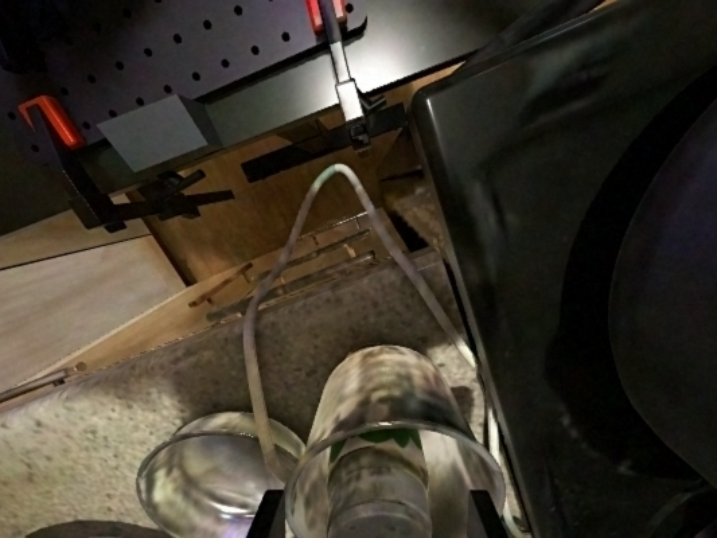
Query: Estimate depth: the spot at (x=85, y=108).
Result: ~0.227 m
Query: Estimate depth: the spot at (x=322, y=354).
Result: ~0.196 m
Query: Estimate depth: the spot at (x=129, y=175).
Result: ~0.255 m
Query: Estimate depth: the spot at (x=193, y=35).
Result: ~0.207 m
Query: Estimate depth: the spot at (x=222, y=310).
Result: ~0.287 m
